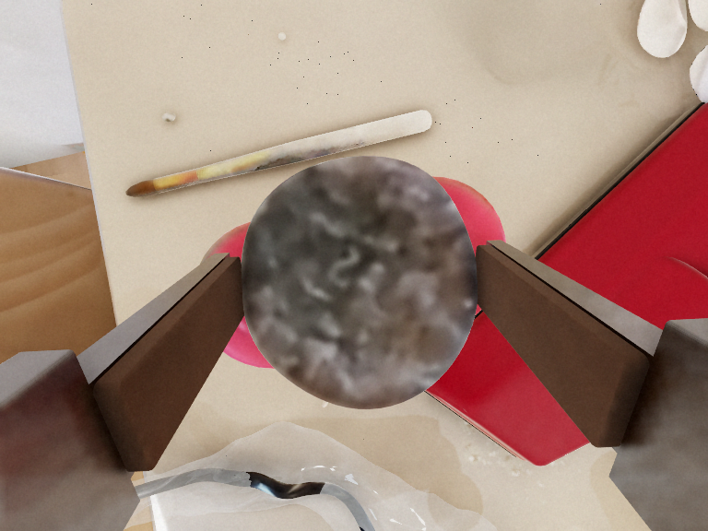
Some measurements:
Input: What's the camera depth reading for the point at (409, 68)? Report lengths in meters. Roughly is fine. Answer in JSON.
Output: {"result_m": 0.21}
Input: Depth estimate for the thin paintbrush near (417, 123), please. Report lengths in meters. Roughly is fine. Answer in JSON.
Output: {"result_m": 0.20}
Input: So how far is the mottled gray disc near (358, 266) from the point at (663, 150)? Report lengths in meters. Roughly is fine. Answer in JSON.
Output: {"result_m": 0.23}
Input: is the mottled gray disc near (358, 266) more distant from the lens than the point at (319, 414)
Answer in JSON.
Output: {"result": false}
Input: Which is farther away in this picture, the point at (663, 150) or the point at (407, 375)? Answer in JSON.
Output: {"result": "point at (663, 150)"}
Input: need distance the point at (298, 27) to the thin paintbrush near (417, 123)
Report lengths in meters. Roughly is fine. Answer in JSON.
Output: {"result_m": 0.11}
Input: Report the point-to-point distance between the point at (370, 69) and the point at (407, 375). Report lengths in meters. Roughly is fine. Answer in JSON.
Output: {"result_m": 0.21}
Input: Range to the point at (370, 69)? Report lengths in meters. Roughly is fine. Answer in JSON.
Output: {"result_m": 0.21}
